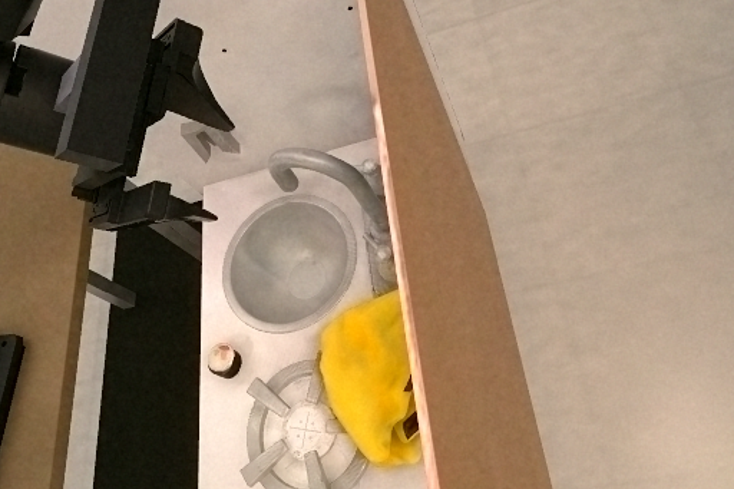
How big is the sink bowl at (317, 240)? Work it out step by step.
Physical span: about 16.3 cm
Edge pixels: (236, 316), (342, 210)
Span in pixels = sqrt((342 - 236)^2 + (316 - 210)^2) = 150 px
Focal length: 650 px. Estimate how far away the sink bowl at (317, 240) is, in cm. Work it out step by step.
Distance from the camera = focal length * physical span / span in pixels = 650 * 16.3 / 150 = 70.6 cm
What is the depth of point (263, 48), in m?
0.611
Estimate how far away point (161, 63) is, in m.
0.371
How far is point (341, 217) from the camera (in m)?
0.718
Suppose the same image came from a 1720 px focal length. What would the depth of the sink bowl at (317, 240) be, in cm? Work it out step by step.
Distance from the camera = focal length * physical span / span in pixels = 1720 * 16.3 / 150 = 186.9 cm
